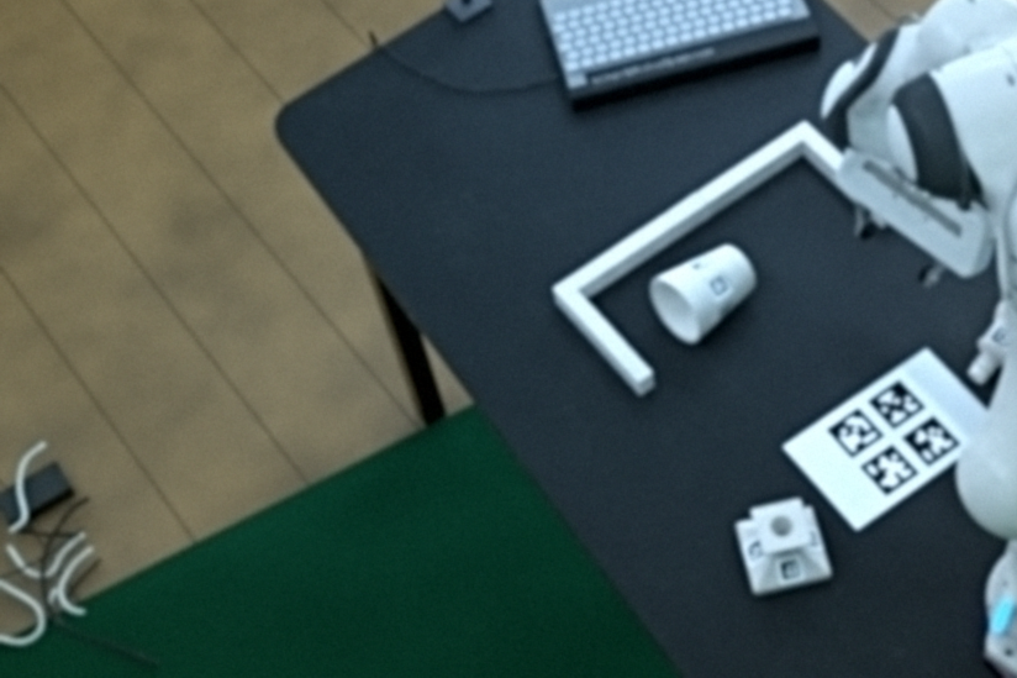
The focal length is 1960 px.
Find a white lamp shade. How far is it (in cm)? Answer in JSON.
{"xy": [695, 303], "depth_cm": 225.4}
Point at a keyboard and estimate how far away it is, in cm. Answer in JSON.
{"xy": [726, 26], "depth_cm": 255.9}
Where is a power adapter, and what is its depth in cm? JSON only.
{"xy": [57, 485], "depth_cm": 309.1}
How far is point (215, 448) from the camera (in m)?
3.14
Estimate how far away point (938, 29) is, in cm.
169.9
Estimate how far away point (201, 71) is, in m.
3.62
